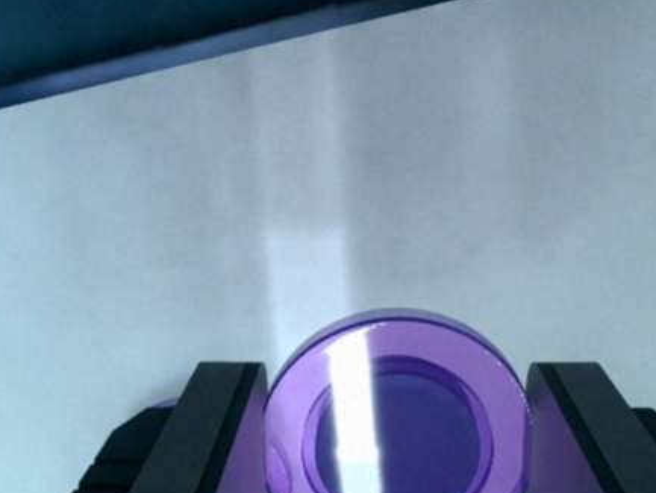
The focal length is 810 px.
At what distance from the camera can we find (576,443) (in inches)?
2.70

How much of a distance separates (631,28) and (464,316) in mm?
50

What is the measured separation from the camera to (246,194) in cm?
12.6

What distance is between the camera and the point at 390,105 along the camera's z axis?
12.1cm

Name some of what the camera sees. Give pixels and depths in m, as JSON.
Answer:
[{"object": "purple magnet", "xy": [367, 442], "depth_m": 0.086}]

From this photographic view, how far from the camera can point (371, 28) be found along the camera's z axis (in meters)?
0.119

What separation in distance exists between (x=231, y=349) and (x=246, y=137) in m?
0.035

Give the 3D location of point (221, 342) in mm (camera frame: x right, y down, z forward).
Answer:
(-17, 15, 132)

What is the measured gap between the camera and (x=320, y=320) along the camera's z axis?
13.1cm

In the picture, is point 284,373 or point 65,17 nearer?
point 284,373

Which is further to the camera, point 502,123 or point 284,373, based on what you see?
point 502,123

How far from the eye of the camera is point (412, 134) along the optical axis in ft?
0.401

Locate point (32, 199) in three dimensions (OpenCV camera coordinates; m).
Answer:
(-0.046, -0.007, 0.128)

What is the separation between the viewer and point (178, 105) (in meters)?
0.123

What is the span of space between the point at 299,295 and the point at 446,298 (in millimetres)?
23

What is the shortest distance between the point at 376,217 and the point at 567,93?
0.034 meters

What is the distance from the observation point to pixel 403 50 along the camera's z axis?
0.391 ft
